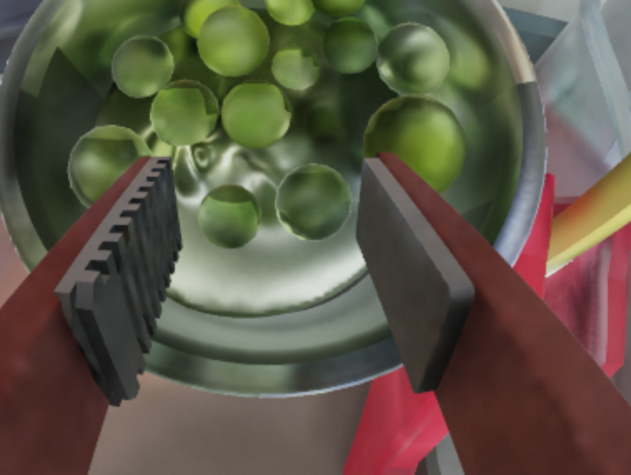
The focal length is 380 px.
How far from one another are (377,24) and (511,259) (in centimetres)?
11.5

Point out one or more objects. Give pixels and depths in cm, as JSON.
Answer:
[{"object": "lime", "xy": [247, 109], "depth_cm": 11.3}]

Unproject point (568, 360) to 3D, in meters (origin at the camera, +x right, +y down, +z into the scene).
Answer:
(0.022, 0.012, 0.028)

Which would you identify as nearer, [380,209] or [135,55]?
[380,209]

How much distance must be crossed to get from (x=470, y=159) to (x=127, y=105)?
12.6 centimetres

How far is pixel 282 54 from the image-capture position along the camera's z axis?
0.411 ft

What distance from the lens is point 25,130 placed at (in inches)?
3.24

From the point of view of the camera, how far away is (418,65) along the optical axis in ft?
0.36

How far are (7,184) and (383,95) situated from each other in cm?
13.1

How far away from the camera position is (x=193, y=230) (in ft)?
0.39

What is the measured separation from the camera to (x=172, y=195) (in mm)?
68

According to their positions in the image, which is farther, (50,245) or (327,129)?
(327,129)

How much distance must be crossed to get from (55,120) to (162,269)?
0.262ft

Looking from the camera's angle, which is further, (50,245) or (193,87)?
(193,87)

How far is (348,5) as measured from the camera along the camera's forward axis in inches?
4.70

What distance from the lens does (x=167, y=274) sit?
0.06 meters

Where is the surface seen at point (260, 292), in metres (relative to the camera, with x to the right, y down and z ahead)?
(-0.018, 0.018, 0.122)

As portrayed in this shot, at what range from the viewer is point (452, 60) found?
0.12m
